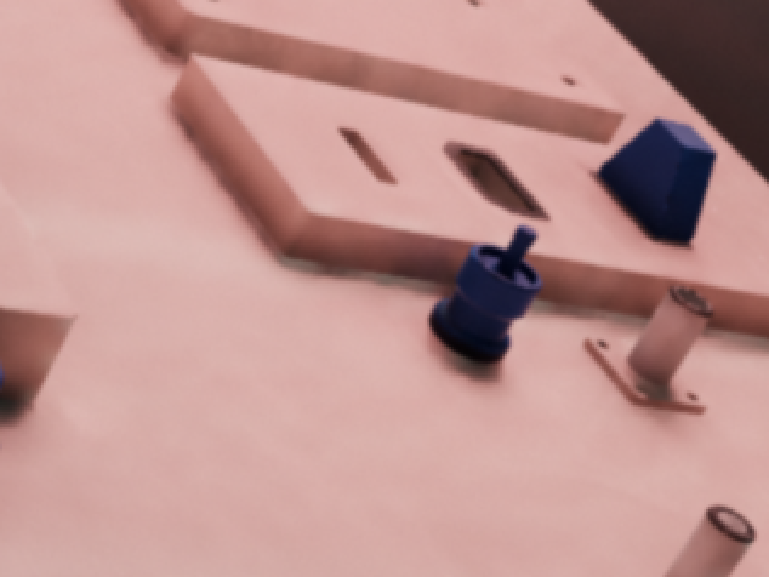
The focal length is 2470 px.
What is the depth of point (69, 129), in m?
0.40
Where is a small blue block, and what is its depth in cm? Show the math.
Pixel: (663, 202)
Edge pixels: (634, 215), (707, 143)
Size in the image = √((707 − 634)² + (215 − 143)²) = 103 px
Physical size ≈ 1.9 cm
Depth = focal length × physical size ÷ size in the image = 2470 × 1.9 ÷ 103 = 45.6 cm
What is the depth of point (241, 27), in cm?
45.0
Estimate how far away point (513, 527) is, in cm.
35.6
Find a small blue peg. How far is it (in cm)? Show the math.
Pixel: (508, 296)
Edge pixels: (457, 353), (524, 225)
Size in the image = √((524 − 457)² + (353 − 225)²) = 144 px
Physical size ≈ 2.3 cm
Depth = focal length × physical size ÷ size in the image = 2470 × 2.3 ÷ 144 = 39.5 cm
